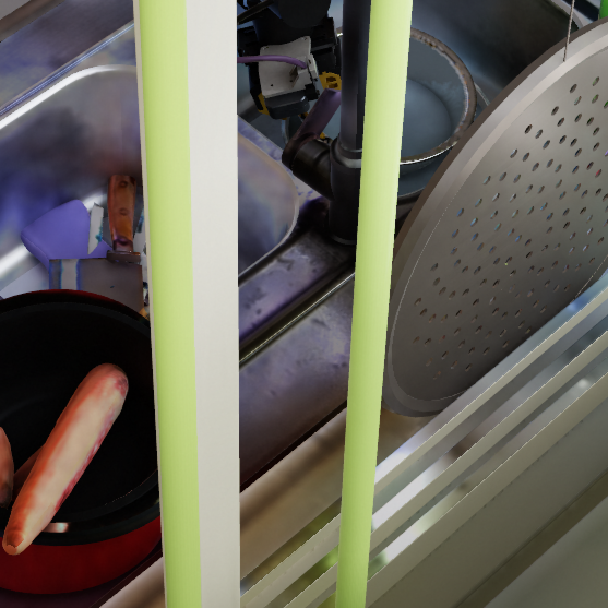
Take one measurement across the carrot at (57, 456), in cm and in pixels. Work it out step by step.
True size ≈ 3.9 cm
Endpoints: (42, 447), (83, 472)
Size in pixels = √((83 − 42)² + (472 − 447)²) = 48 px
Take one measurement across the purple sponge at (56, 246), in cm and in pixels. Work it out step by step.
True size ≈ 6.2 cm
Endpoints: (38, 258), (89, 226)
Size in pixels = √((89 − 38)² + (258 − 226)²) = 60 px
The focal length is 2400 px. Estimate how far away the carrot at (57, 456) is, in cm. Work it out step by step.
Depth = focal length × true size ÷ size in pixels = 2400 × 3.9 ÷ 48 = 195.0 cm
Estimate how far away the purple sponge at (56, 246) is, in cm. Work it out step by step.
Depth = focal length × true size ÷ size in pixels = 2400 × 6.2 ÷ 60 = 248.0 cm
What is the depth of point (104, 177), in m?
2.501
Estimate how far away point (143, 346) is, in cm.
207.9
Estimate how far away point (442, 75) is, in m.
2.573
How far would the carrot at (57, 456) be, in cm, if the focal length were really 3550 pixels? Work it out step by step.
Depth = focal length × true size ÷ size in pixels = 3550 × 3.9 ÷ 48 = 288.4 cm
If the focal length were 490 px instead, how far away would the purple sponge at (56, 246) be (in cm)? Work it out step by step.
Depth = focal length × true size ÷ size in pixels = 490 × 6.2 ÷ 60 = 50.6 cm
